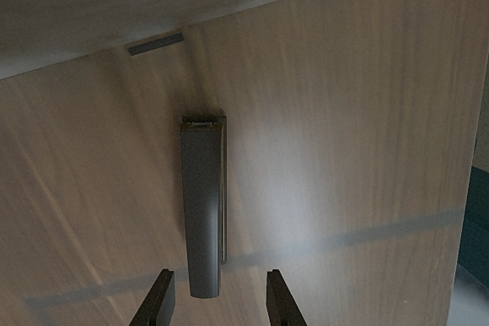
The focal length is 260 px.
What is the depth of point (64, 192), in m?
0.249
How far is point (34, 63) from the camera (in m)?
0.183
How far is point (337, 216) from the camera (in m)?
0.262
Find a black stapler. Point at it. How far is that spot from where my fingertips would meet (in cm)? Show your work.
Where the fingertips would meet: pixel (220, 288), depth: about 15.5 cm
Black stapler: pixel (201, 245), depth: about 20.8 cm
Forward = object depth - fingertip depth = 20.8 - 15.5 = 5.3 cm
Right of the fingertips: about -1.6 cm
Down from the fingertips: about -1.2 cm
Total distance = sqrt(forward^2 + right^2 + down^2) = sqrt(5.3^2 + (-1.6)^2 + (-1.2)^2) = 5.7 cm
